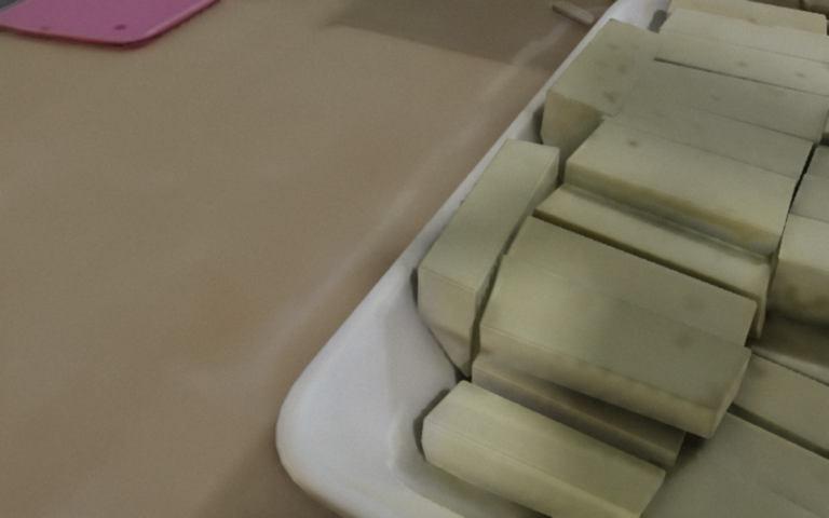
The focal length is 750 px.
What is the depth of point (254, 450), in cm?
18.2
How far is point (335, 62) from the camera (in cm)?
32.4
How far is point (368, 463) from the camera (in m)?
0.16
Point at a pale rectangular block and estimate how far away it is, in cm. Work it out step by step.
Position in the image: (684, 364)
Edge pixels: (487, 303), (735, 394)
Apparent size = √((735 − 487)² + (394 − 303)²) = 264 px
Actual size ≈ 5.3 cm
Depth = focal length × actual size / apparent size = 750 × 5.3 / 264 = 15.1 cm
